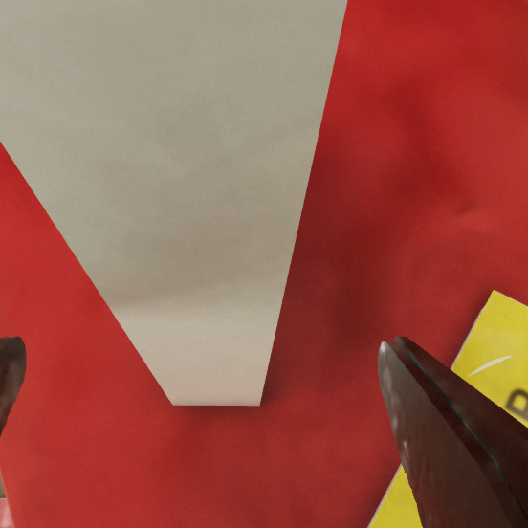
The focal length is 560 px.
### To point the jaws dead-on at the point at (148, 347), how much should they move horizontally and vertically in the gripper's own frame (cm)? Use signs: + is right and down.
[-1.2, 1.2]

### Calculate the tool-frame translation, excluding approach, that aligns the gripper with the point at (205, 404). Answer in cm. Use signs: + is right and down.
[-0.4, 6.1]

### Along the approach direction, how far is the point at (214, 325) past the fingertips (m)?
0.009

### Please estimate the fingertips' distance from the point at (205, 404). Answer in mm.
89

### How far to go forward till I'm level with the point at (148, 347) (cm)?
1.9

